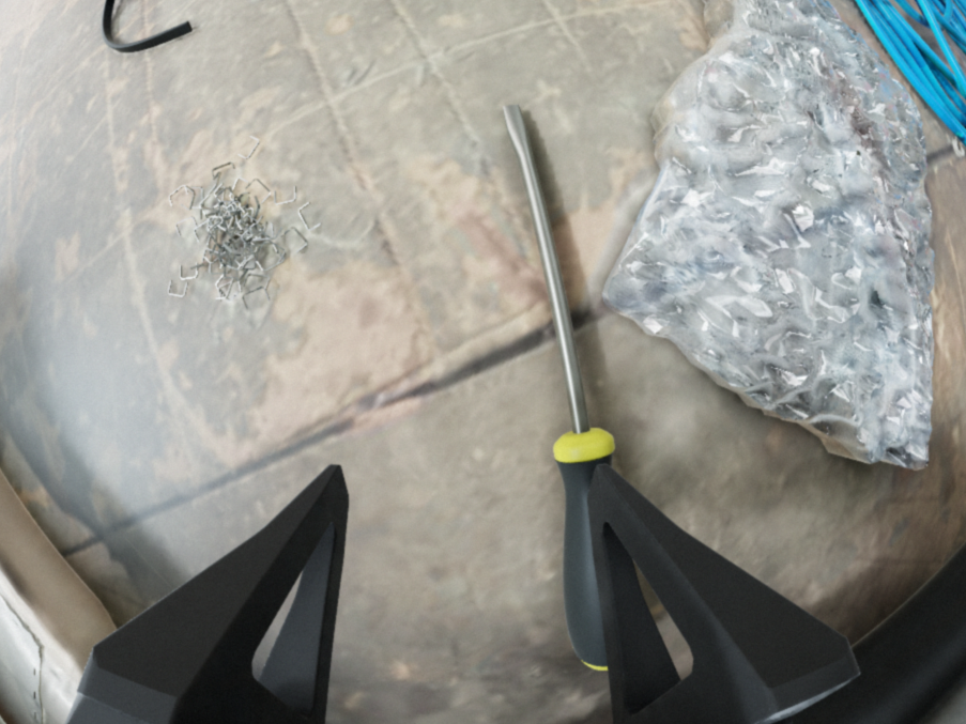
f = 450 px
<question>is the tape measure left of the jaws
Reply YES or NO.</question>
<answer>YES.</answer>
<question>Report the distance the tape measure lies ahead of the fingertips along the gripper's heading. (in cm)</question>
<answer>18.7</answer>
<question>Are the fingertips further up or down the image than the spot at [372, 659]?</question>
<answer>Up.</answer>
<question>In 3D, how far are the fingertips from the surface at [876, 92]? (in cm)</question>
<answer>32.8</answer>
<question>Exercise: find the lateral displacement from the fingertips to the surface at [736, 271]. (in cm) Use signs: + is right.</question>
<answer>+12.3</answer>
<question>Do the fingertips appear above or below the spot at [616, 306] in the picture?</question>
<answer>Below.</answer>
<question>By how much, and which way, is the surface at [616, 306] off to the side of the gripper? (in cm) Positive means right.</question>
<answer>+6.4</answer>
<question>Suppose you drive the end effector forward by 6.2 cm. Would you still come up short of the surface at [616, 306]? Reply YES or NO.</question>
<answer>YES.</answer>
